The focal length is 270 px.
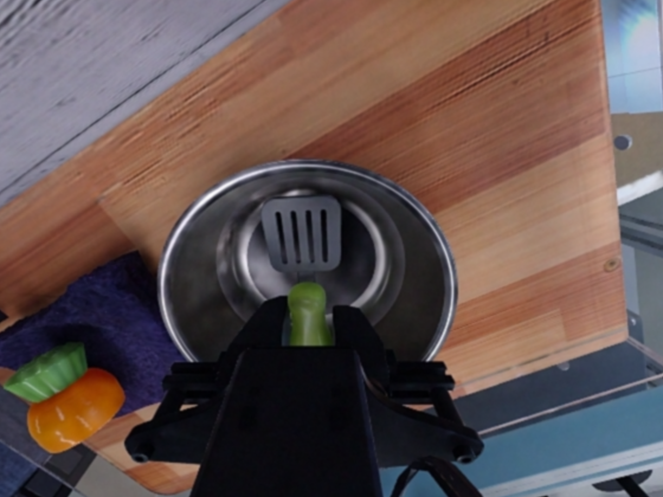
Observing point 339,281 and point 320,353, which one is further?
point 339,281

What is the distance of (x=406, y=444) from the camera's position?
0.074 meters

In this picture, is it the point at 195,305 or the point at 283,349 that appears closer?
the point at 283,349

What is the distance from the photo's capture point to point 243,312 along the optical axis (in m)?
0.149

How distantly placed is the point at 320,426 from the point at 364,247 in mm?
107

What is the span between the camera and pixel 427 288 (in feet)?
0.388

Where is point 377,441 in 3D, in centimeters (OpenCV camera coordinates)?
(1.3, 5.4, 7.4)

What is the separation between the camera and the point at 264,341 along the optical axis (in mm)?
97

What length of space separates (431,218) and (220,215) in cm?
8.3

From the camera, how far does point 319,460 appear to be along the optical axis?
4.0 centimetres

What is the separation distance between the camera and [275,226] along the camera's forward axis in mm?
112

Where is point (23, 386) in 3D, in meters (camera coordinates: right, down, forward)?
(-0.143, 0.064, 0.116)

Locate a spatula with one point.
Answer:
(306, 314)

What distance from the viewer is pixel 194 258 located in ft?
0.365

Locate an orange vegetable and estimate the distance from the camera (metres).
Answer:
(97,395), 0.131 metres

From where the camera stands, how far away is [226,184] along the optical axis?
0.084 meters

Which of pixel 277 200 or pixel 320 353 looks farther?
pixel 277 200

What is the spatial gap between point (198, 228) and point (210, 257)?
0.029 metres

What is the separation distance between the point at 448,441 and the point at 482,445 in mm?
10
